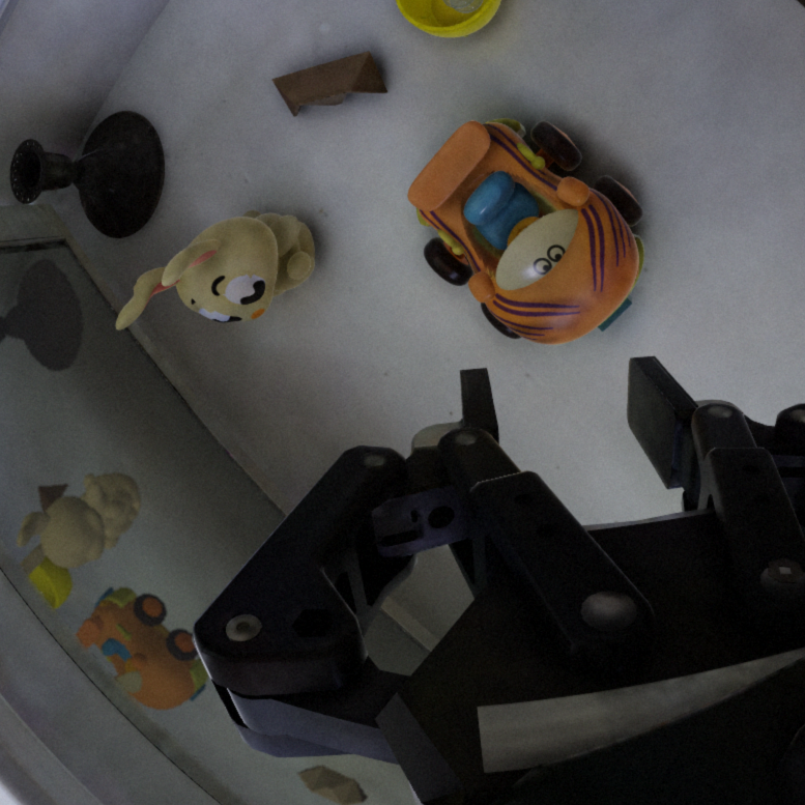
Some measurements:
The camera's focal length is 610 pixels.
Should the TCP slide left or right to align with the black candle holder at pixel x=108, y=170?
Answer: Left, no doubt.
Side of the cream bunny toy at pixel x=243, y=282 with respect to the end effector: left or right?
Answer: Hmm, left.
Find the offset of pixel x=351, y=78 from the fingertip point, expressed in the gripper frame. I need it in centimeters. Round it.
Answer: Roughly 8 centimetres to the left, 10 centimetres up and 20 centimetres forward.
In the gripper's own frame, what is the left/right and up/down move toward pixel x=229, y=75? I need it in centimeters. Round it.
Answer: Move 17 centimetres to the left and 12 centimetres up.
